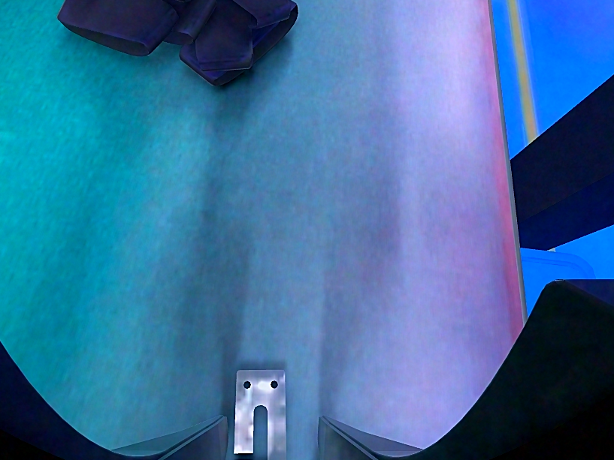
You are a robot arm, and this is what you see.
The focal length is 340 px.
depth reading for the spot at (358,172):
163 mm
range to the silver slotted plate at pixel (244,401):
120 mm
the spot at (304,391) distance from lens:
126 mm
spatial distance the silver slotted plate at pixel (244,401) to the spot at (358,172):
111 mm
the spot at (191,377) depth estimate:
123 mm
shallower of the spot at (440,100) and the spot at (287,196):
the spot at (287,196)
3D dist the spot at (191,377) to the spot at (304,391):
44 mm
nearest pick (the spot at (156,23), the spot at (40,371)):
the spot at (40,371)
